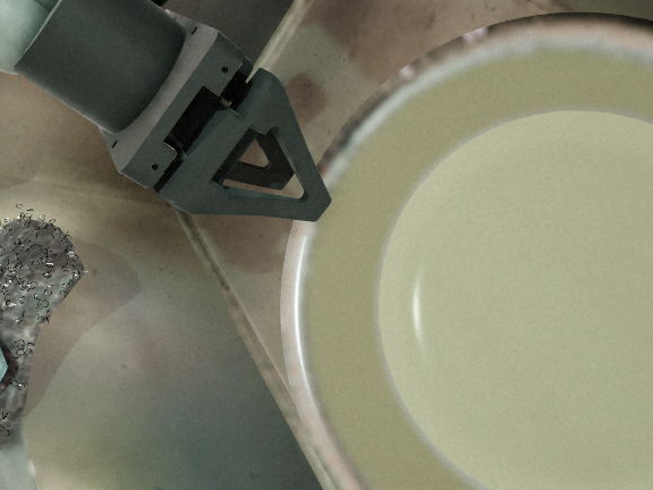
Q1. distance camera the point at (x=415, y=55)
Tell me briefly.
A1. Roughly 40.6 cm.

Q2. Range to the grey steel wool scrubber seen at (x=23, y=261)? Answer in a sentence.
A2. That's 33.5 cm.

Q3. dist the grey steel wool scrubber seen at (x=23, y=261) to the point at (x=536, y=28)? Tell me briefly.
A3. Just about 30.4 cm.

